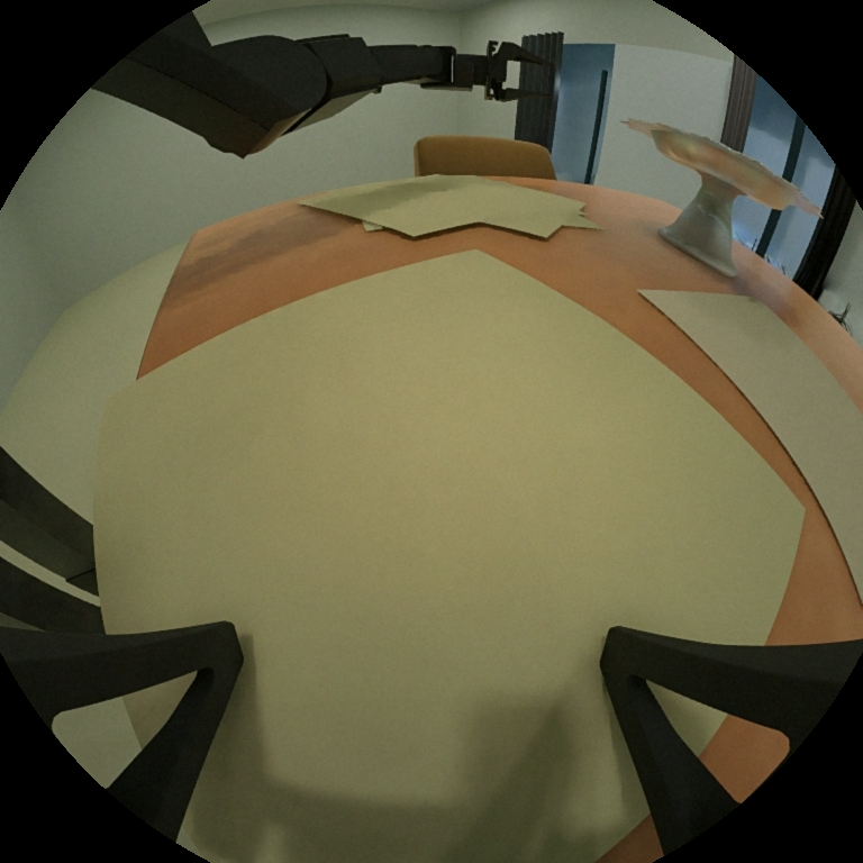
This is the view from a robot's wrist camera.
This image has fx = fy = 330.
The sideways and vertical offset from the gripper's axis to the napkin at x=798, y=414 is 26.3 cm to the right and 6.7 cm up.
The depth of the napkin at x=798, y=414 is 13.2 cm.
